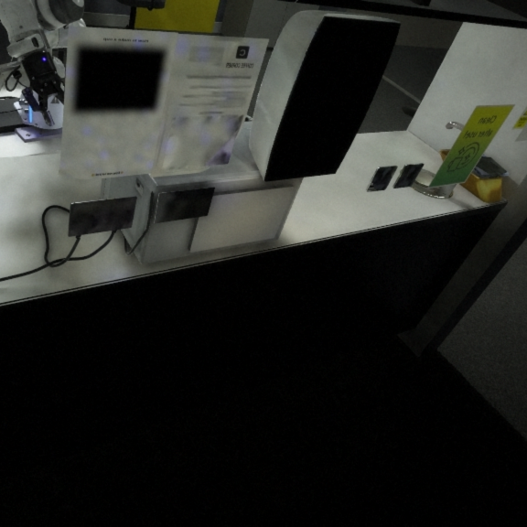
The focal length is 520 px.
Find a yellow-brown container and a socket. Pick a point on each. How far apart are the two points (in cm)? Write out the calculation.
Yellow-brown container: pixel (483, 188), depth ≈ 204.4 cm
Socket: pixel (124, 209), depth ≈ 111.7 cm
Difference in the image plane ≈ 126.7 cm
Depth difference = 204.4 - 111.7 = 92.7 cm
Total distance = √(difference in the image plane² + depth difference²) = √(126.7² + 92.7²) = 157.0 cm
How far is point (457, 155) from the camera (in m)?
1.670
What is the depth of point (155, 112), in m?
0.993
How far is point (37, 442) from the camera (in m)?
1.569
